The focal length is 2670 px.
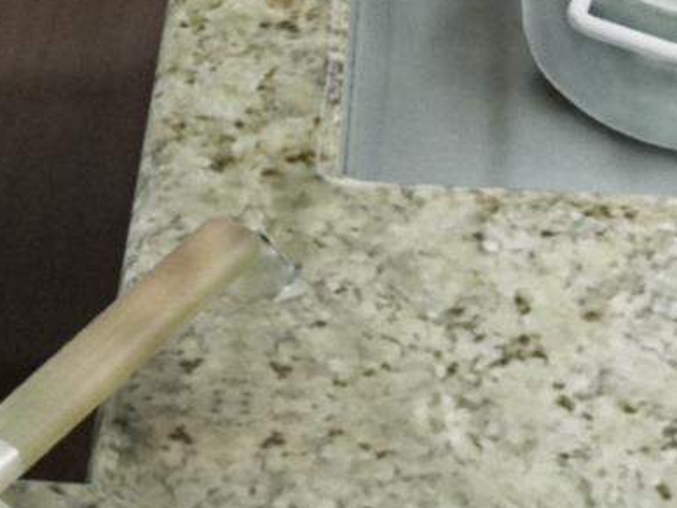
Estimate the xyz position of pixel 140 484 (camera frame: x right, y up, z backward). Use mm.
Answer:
(-78, -91, -1055)

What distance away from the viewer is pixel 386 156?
149.2 centimetres

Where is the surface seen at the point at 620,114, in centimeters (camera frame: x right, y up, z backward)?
(15.8, 7.8, -149.5)

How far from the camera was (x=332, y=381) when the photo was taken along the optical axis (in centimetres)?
110.6

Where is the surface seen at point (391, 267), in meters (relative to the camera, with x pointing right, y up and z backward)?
(0.023, -0.006, -1.165)

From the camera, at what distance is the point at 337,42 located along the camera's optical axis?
4.266ft

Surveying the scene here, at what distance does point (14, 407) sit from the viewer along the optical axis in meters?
1.013

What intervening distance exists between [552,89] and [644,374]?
462mm

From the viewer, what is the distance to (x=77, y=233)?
257.2cm

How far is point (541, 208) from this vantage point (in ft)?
3.937

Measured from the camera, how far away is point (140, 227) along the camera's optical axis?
118.4 centimetres

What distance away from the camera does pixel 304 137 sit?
123.9 centimetres

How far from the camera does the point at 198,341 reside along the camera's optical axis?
1.124m
